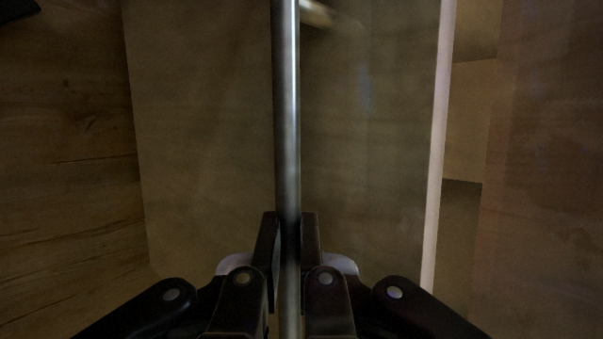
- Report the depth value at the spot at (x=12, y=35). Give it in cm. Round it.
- about 49 cm
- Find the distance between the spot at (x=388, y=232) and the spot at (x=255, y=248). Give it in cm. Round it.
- about 6 cm
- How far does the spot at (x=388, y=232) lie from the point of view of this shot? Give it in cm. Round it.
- about 12 cm
